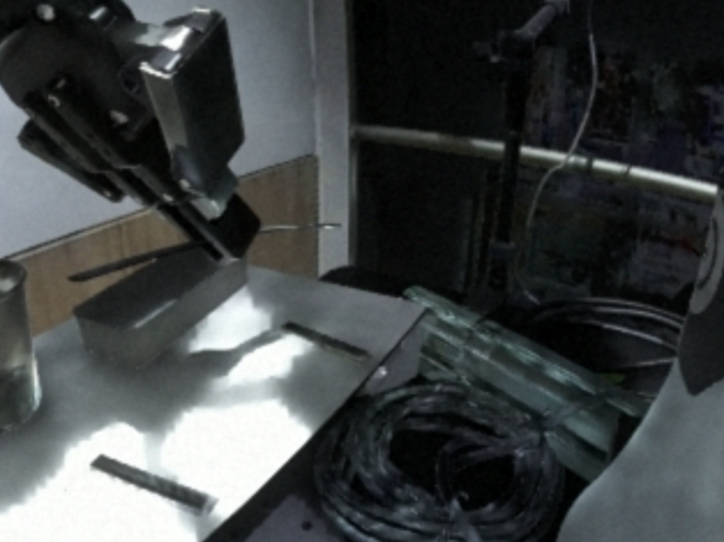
The grey rectangular block seen at <171, 294> is how far from the camera (cm)? Round it. Don't use digits.
Answer: twenty-nine centimetres
Judging by depth only, is the surface at <293, 194> nearer to the viewer than the small white board seen at <275, 367>? (yes/no)
Answer: no
From where the camera sits, does the surface at <169, 423> lie nearer than the surface at <111, 104>? (yes/no)
Answer: no
What's the as-the-crow-flies distance from the grey rectangular block seen at <171, 294> to the small white board seen at <275, 367> (cm)? Round it. Don't use digits.
Answer: eight centimetres
Which is nearer in depth, the surface at <508, 462> or the surface at <277, 151>?
Answer: the surface at <508, 462>
The surface at <321, 303> — depth (cm)? Round it. Don't use digits.
Answer: thirty-five centimetres
